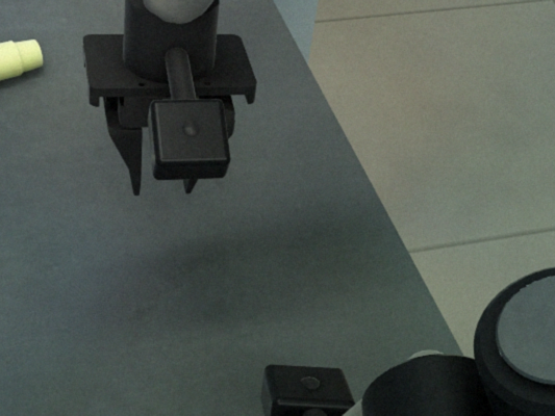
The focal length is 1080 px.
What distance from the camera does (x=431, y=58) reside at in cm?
216.5

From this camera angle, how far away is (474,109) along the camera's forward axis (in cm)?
208.1

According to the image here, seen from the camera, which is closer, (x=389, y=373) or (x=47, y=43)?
(x=389, y=373)

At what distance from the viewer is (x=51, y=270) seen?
828mm

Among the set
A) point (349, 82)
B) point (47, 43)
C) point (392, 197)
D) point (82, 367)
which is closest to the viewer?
point (82, 367)

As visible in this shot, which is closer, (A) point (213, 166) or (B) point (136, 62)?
(A) point (213, 166)

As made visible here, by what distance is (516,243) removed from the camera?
6.136 ft

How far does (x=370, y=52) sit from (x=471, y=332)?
2.210ft

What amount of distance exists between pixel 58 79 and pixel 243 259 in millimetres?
253

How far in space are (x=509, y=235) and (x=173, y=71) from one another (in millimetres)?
1343

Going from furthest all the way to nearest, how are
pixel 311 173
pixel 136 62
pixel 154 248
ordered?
pixel 311 173 > pixel 154 248 > pixel 136 62

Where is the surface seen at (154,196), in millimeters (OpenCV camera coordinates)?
(-100, -10, 887)

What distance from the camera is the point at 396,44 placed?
85.97 inches

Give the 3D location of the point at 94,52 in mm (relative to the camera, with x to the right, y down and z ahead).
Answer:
(-114, -97, 674)

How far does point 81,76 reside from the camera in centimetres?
96.9

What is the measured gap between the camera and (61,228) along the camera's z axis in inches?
33.69

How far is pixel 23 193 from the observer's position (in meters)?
0.874

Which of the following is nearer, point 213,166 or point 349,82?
point 213,166

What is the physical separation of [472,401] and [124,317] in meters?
0.449

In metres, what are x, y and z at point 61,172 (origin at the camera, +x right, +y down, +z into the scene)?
(-0.177, -0.030, 0.894)

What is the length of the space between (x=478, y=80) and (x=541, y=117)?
5.74 inches

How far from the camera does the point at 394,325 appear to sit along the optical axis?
826 millimetres

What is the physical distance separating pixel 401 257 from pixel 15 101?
0.360 metres
